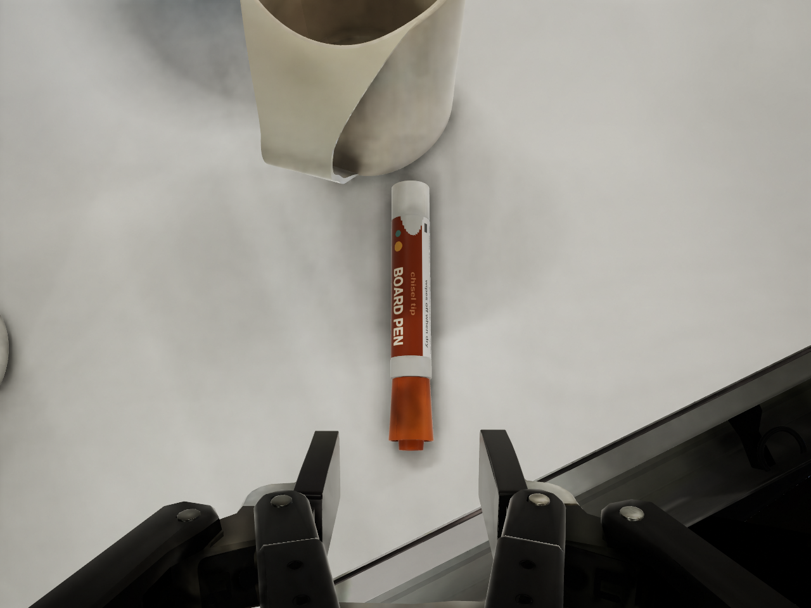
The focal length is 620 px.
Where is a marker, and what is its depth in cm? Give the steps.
Location: (410, 333)
Opposite edges: (411, 180), (411, 450)
Size in the image = 450 − 180 = 270 px
Real size ≈ 11.7 cm
Distance = focal length × real size ÷ size in the image = 620 × 11.7 ÷ 270 = 26.9 cm
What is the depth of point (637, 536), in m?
0.12
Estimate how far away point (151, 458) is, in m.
0.27
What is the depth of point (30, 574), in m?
0.26
